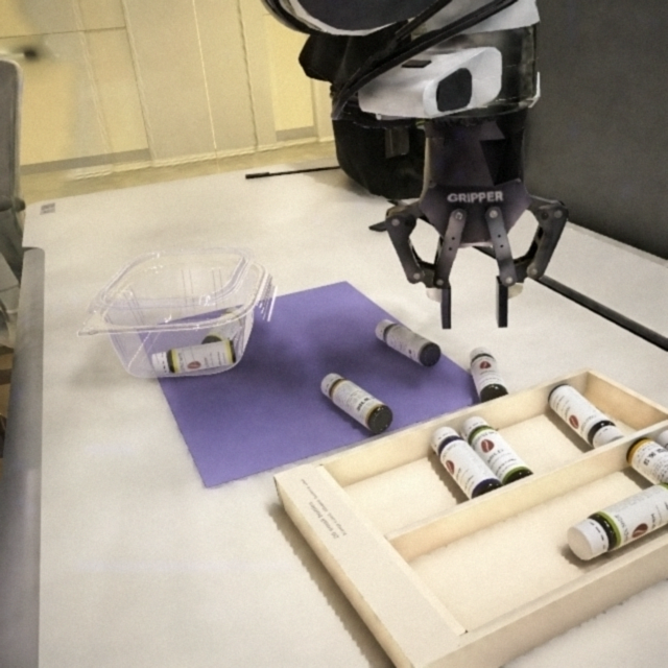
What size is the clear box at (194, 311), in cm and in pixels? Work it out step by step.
Physical span ≈ 17.7 cm
Edges: (88, 317), (273, 307)
Span in pixels = √((273 − 88)² + (317 − 307)²) = 185 px
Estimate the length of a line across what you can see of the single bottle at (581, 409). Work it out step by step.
Physical span ≈ 2.3 cm
Edges: (569, 424), (589, 402)
Span in pixels = √((589 − 569)² + (424 − 402)²) = 30 px
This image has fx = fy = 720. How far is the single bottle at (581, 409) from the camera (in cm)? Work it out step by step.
Depth = focal length × physical span ÷ span in pixels = 720 × 2.3 ÷ 30 = 55.2 cm
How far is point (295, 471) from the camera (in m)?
0.497
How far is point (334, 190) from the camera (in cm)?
131.4
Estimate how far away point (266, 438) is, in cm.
58.5
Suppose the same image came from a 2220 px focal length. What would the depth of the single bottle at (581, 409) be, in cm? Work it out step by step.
Depth = focal length × physical span ÷ span in pixels = 2220 × 2.3 ÷ 30 = 170.2 cm
